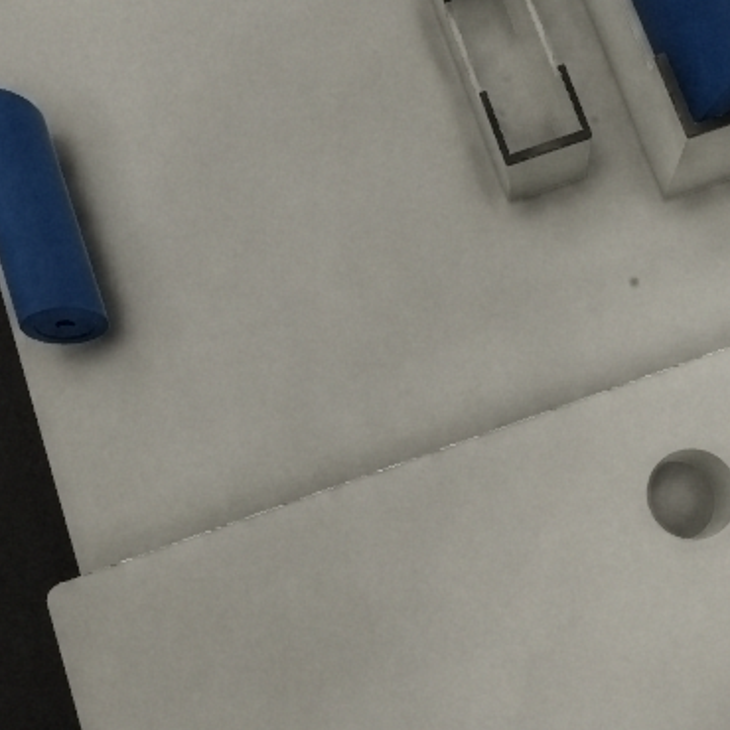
**Question:** From where this photo was taken, how far away is the thin blue cylinder near (48, 265)?
(A) 0.232 meters
(B) 0.143 meters
**Answer:** B

**Question:** Find the distance between the thin blue cylinder near (48, 265) and the spot at pixel (391, 26).
(A) 0.142 meters
(B) 0.090 meters
**Answer:** B

**Question:** Would the spot at pixel (358, 727) be farther from the viewpoint than the spot at pixel (391, 26)?
(A) No
(B) Yes
**Answer:** A

